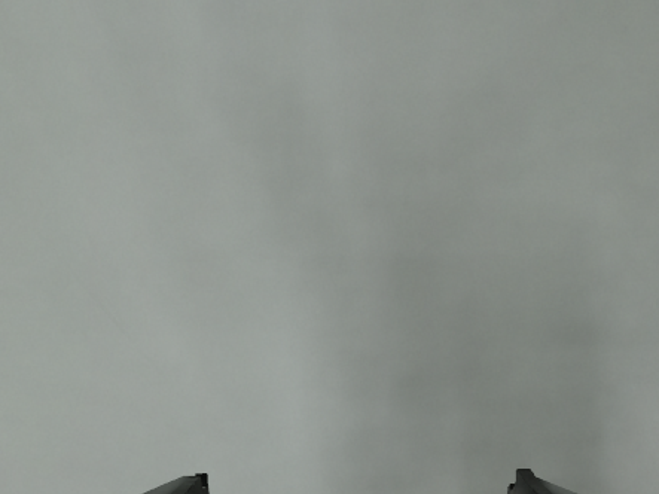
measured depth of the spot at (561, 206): 22.8 centimeters
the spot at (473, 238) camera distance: 23.3 centimeters
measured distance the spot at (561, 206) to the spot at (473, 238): 2.2 centimeters
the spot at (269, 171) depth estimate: 23.2 centimeters
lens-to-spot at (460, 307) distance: 23.9 centimeters
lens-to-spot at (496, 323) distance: 23.9 centimeters
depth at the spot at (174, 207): 23.7 centimeters
